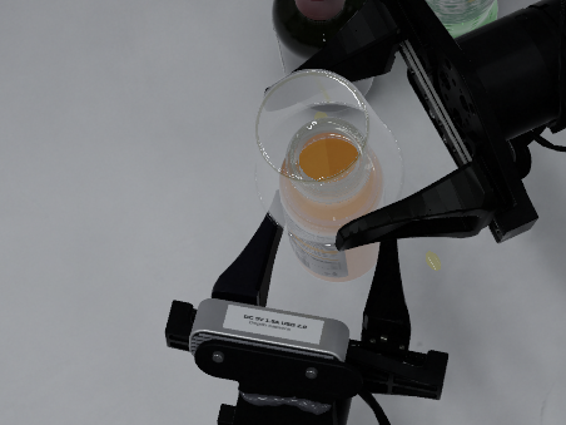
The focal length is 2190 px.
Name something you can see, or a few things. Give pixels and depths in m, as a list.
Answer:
- transparent cup (322, 184): 1.003 m

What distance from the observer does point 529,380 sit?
1.419 m

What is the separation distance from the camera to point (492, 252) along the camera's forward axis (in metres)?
1.436

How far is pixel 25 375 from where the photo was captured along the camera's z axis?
4.715 ft

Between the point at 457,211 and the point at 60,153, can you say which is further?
the point at 60,153

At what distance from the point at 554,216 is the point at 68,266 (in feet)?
1.054

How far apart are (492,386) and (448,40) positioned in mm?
405

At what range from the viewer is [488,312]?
142.8 cm

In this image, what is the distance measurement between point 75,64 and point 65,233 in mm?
115

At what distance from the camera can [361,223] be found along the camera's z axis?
1.048m

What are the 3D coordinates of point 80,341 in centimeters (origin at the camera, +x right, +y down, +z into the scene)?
(-13.3, 8.5, 143.9)

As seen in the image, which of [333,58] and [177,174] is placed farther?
[177,174]

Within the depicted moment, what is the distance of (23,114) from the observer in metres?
1.470

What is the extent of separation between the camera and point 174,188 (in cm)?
145.5

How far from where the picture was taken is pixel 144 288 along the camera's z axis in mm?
1444

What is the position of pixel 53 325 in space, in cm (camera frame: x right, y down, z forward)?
(-15.1, 7.4, 144.2)

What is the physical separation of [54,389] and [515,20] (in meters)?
0.490
